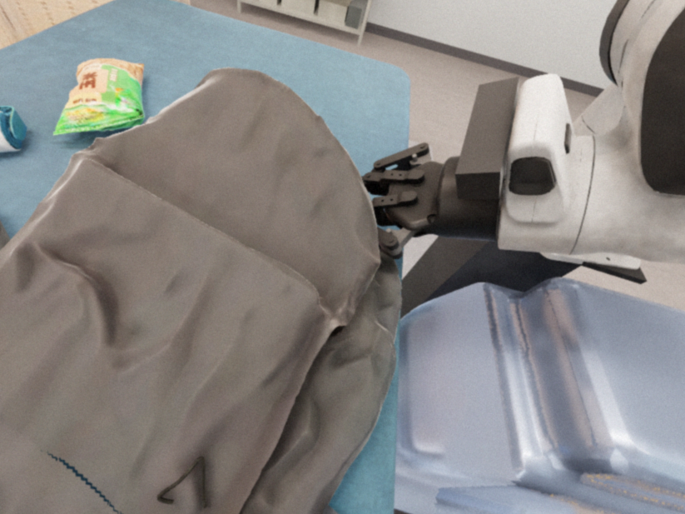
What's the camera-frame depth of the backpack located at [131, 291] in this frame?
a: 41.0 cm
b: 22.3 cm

b

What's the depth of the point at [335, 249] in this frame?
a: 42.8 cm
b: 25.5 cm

b

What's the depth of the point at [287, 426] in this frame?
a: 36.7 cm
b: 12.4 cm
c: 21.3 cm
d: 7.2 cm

c

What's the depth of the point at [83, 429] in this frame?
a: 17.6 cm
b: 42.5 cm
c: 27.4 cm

a

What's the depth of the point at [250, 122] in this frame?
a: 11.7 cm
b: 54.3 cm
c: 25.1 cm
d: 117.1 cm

c

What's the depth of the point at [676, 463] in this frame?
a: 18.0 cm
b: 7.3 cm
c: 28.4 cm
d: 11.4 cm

c

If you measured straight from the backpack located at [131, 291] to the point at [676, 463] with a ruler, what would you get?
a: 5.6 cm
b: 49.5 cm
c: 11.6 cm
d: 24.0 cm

b

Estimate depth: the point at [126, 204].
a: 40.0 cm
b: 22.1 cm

b

